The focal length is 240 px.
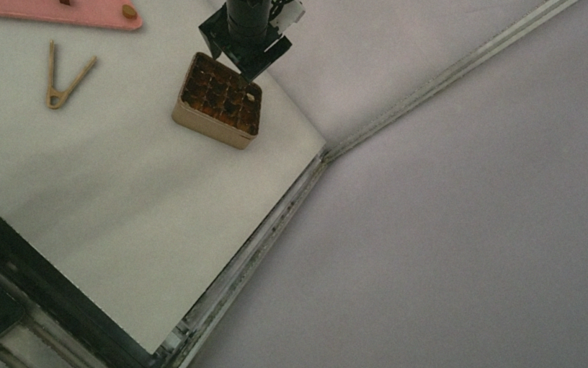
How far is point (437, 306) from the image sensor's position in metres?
0.194

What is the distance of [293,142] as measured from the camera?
725 millimetres

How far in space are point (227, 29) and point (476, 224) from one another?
0.406m

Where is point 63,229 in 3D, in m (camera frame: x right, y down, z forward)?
(-0.328, 0.063, 0.323)

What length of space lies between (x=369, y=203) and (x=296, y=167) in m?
0.311

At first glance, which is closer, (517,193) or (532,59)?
(517,193)

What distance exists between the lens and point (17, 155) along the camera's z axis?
0.321 metres

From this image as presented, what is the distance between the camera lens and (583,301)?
0.461 ft

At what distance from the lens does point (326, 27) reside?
25.32 inches

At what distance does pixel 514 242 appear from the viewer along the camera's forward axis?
0.630 feet

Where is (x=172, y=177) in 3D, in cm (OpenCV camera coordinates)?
(-23.7, -1.3, 44.9)

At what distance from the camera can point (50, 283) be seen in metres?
0.309

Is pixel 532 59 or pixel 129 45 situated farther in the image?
pixel 129 45

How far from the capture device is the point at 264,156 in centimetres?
62.5

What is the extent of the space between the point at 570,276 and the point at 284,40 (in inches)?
16.56

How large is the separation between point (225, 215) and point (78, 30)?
46.6 centimetres

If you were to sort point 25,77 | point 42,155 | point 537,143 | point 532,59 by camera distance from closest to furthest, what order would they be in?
1. point 537,143
2. point 42,155
3. point 25,77
4. point 532,59
